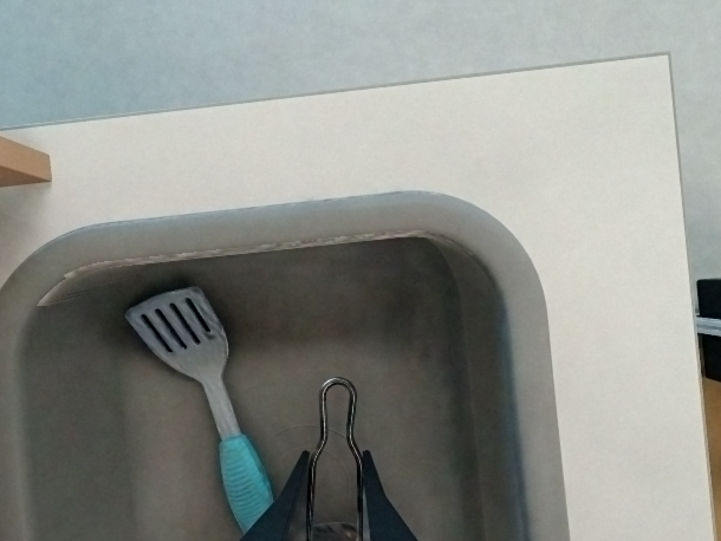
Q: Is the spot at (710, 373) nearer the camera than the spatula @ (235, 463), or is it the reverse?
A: Should be the spatula @ (235, 463).
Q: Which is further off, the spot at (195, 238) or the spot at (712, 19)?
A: The spot at (712, 19), I'd say.
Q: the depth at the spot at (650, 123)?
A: Roughly 5.7 inches from the viewpoint.
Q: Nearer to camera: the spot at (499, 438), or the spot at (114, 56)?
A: That's the spot at (499, 438).
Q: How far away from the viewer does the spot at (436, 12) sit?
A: 32.7 inches, roughly.
